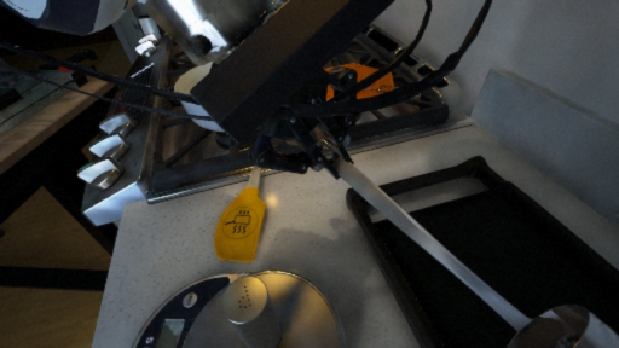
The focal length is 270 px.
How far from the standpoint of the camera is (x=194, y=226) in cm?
38.4

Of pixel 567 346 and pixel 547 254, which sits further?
pixel 547 254

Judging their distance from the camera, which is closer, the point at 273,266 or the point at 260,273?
the point at 260,273

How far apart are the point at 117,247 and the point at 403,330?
1.205ft

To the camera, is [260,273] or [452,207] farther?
[452,207]

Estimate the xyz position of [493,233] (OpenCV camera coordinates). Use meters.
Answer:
(0.222, 0.072, 0.329)

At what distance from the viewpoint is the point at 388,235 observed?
335 millimetres

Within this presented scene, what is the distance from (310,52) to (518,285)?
1.032 ft

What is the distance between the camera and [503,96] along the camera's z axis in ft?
1.505

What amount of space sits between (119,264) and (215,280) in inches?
5.76

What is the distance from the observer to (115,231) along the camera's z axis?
879 mm

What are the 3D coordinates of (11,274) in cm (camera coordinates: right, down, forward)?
(-128.0, 43.4, 117.5)

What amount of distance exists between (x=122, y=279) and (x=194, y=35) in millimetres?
308

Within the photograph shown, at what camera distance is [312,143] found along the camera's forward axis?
26.9 centimetres

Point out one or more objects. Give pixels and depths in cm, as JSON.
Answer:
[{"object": "yellow spatula", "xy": [227, 242], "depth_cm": 35.6}, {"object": "steel utensil", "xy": [563, 331], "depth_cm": 19.7}, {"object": "range knob", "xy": [109, 168], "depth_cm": 42.5}, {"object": "salt shaker", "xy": [253, 319], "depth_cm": 17.7}]

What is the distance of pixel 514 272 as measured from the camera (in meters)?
0.294

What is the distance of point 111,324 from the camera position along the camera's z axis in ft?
0.969

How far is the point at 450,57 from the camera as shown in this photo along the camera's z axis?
165 millimetres
